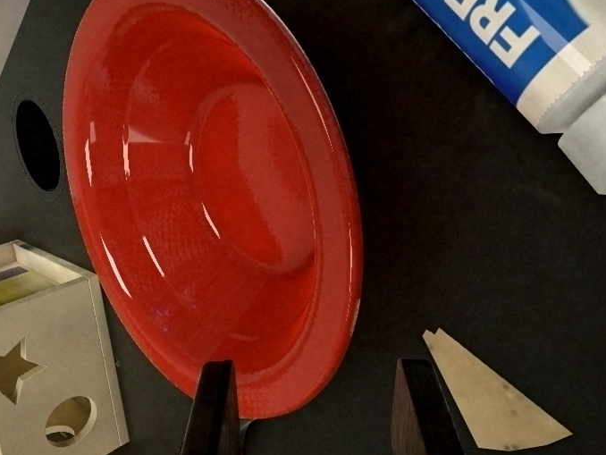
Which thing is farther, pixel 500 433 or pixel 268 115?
pixel 268 115

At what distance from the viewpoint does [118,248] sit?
0.918 feet

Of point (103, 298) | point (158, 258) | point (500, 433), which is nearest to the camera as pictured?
point (500, 433)

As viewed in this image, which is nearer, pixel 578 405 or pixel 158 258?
pixel 578 405

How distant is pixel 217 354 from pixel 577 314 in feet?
0.471

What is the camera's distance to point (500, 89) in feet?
0.479

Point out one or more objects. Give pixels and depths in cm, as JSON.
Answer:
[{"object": "red bowl", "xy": [231, 224], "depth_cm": 28.1}]

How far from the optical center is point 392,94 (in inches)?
7.86

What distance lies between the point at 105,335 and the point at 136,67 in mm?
238

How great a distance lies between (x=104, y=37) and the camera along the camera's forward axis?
8.98 inches

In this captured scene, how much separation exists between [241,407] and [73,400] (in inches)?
12.52

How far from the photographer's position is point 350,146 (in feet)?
0.717

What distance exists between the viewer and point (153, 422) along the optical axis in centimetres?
41.0

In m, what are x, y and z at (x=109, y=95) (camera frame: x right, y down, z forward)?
(-0.087, -0.059, 0.254)

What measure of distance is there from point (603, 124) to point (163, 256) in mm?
211

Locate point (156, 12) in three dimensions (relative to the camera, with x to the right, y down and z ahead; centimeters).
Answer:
(-5.3, -7.7, 20.4)

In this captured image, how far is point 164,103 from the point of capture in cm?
26.3

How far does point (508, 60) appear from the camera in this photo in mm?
136
